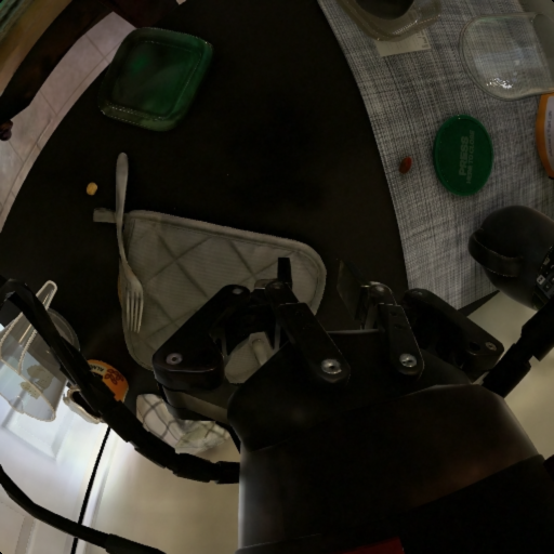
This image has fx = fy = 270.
| camera range to the green lid seen at 473,150 | 20.6 centimetres |
| range to the clear stemless glass seen at 499,78 | 12.5 centimetres |
| farther item, the spot at 187,462 vs the silver fork seen at 120,180 | The silver fork seen at 120,180 |
